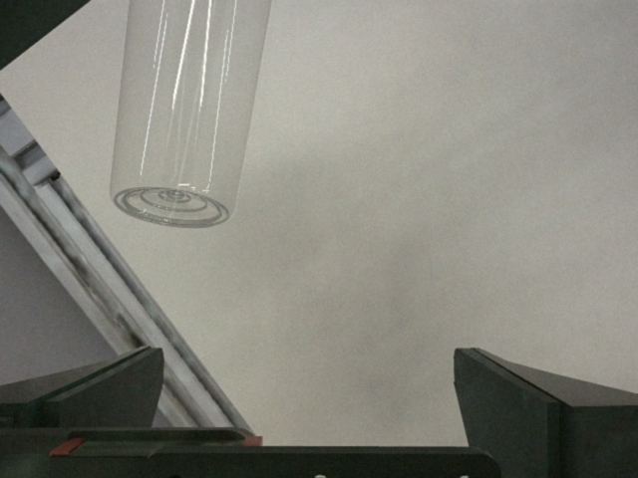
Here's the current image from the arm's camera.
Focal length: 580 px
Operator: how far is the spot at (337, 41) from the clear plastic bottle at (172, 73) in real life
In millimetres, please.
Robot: Roughly 85 mm
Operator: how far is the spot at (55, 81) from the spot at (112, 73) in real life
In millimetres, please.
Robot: Roughly 30 mm
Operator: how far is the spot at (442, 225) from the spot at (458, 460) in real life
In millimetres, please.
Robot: Roughly 222 mm
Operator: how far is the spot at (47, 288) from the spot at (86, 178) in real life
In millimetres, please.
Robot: Roughly 92 mm
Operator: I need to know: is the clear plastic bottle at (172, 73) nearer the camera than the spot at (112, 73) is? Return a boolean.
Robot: True
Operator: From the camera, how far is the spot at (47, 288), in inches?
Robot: Roughly 14.0 in
